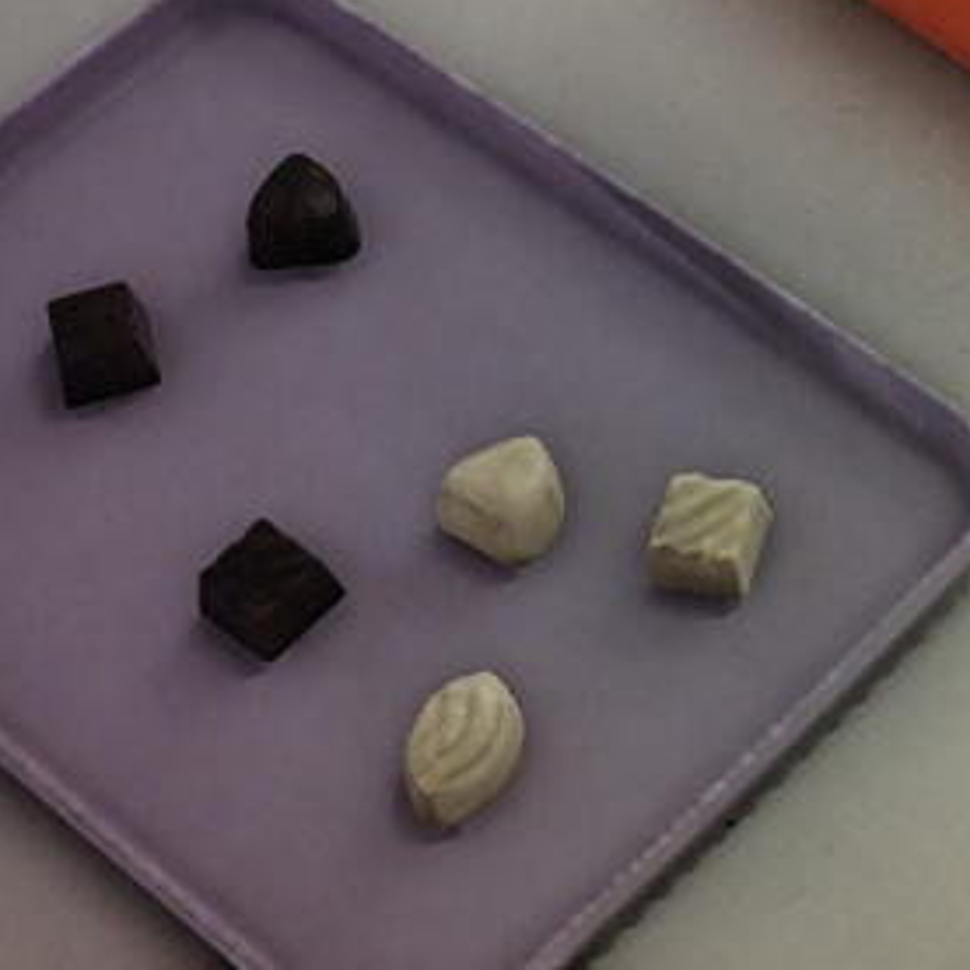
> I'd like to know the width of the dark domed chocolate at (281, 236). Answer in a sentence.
A grasp on the dark domed chocolate at (281, 236) requires a jaw opening of about 2.7 cm.
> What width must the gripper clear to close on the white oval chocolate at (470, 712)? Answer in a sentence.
Side to side, the width of the white oval chocolate at (470, 712) is about 3.4 cm.
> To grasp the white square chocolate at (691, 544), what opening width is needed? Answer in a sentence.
In reality, the white square chocolate at (691, 544) is 2.7 cm wide.
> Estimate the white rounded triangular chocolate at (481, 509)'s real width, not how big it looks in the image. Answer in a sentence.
Side to side, the width of the white rounded triangular chocolate at (481, 509) is about 2.9 cm.
